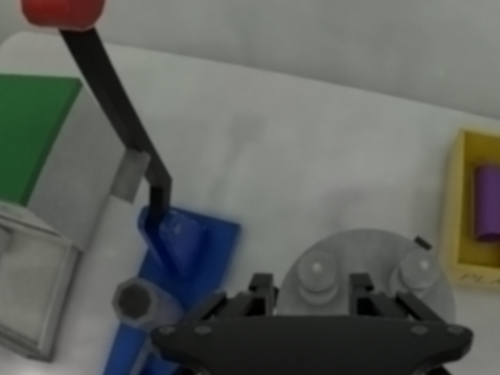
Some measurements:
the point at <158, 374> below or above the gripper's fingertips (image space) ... below
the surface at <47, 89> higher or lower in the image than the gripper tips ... higher
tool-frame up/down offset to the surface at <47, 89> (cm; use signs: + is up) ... 11.0
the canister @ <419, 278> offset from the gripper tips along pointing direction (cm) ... 2.1
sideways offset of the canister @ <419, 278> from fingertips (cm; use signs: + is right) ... 5.3
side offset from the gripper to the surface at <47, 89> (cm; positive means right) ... -23.3
